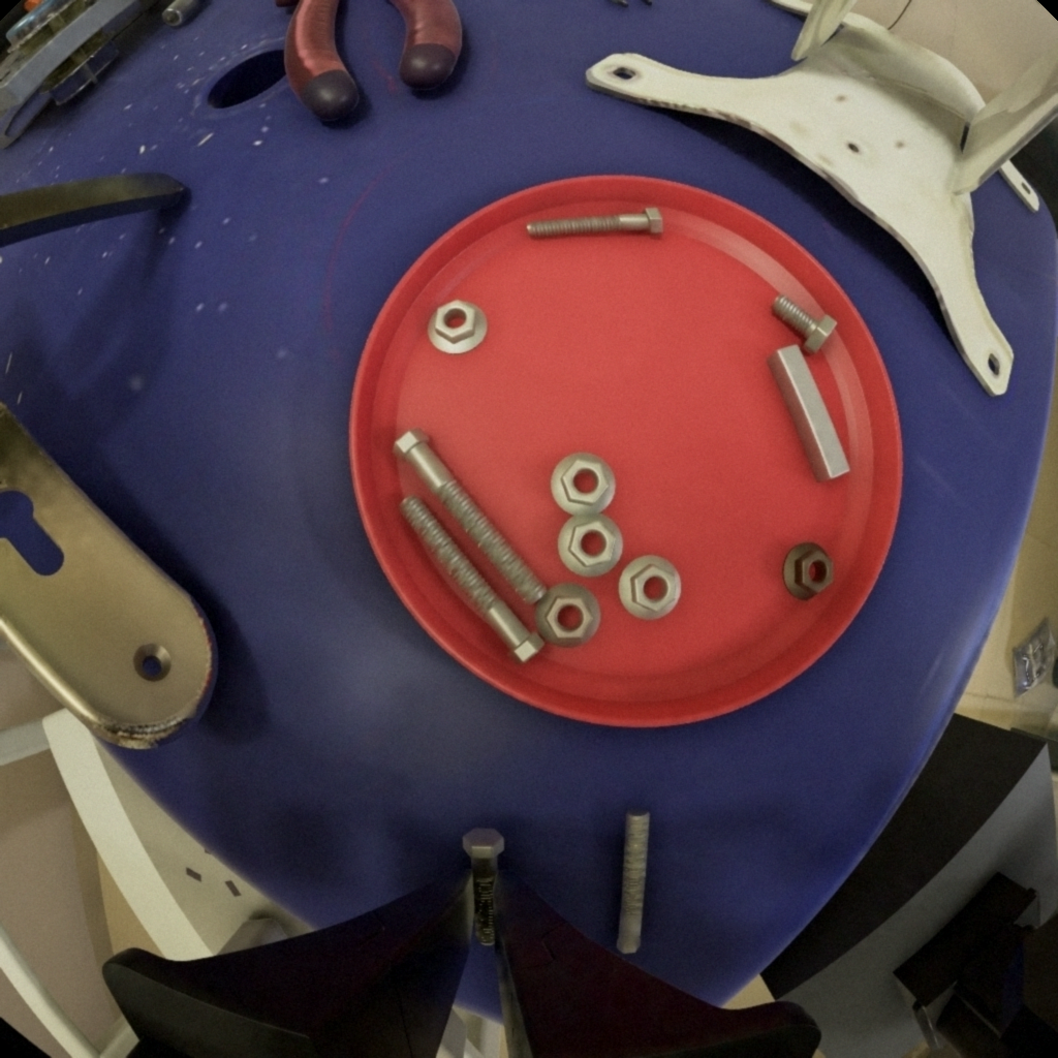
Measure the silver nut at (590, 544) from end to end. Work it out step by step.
Actual span ~ 1.4 cm
Edge pixels: (557, 544), (623, 544)
Span in the image = 623 - 557 = 66 px
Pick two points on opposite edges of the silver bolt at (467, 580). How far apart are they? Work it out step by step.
Actual span ~ 4.2 cm
Edge pixels: (399, 503), (532, 655)
Span in the image = sqrt((532 - 399)**2 + (655 - 503)**2) = 202 px
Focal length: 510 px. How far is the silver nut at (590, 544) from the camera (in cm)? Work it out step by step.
Depth = focal length * actual span / span in the image = 510 * 1.4 / 66 = 10.8 cm
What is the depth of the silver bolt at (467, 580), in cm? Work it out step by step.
Depth = focal length * actual span / span in the image = 510 * 4.2 / 202 = 10.6 cm
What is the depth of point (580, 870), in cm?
10.6
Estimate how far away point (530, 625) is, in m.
0.107
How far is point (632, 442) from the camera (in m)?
0.110
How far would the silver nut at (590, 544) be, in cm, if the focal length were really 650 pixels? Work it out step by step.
Depth = focal length * actual span / span in the image = 650 * 1.4 / 66 = 13.8 cm
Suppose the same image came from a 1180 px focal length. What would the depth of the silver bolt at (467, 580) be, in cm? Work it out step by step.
Depth = focal length * actual span / span in the image = 1180 * 4.2 / 202 = 24.5 cm
